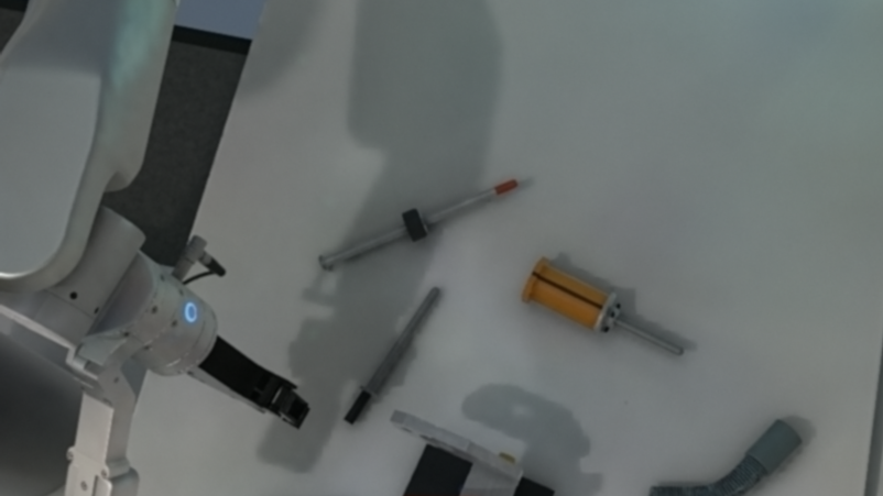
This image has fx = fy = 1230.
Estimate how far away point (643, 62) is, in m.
1.12
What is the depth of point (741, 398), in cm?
102.1
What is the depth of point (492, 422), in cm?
101.3
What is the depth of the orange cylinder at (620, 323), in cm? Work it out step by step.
Real size ≈ 14.1 cm
Edges: (528, 277), (682, 354)
Size in pixels = √((682 - 528)² + (354 - 277)²) = 172 px
Distance from the camera = focal length · real size / size in pixels = 1230 · 14.1 / 172 = 100.8 cm
